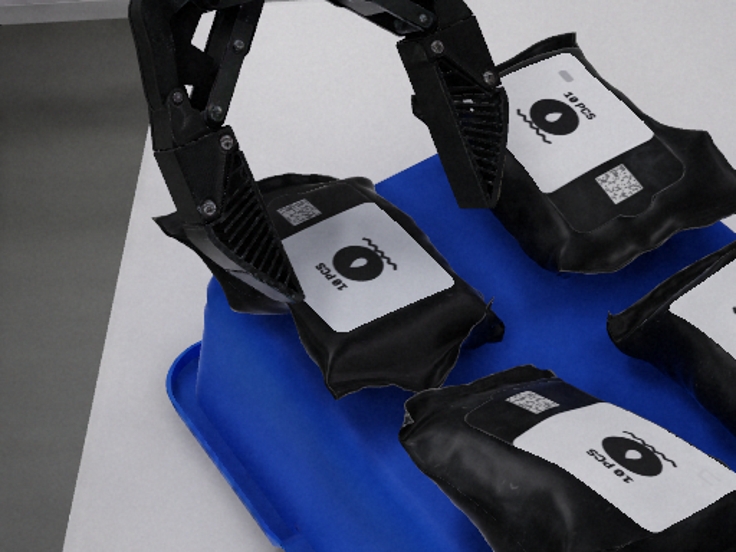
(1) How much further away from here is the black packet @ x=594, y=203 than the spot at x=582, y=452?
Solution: 12 centimeters more distance.
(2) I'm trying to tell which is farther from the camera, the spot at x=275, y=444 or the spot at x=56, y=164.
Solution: That's the spot at x=56, y=164.
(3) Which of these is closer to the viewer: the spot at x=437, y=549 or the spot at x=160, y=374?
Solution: The spot at x=437, y=549 is closest.
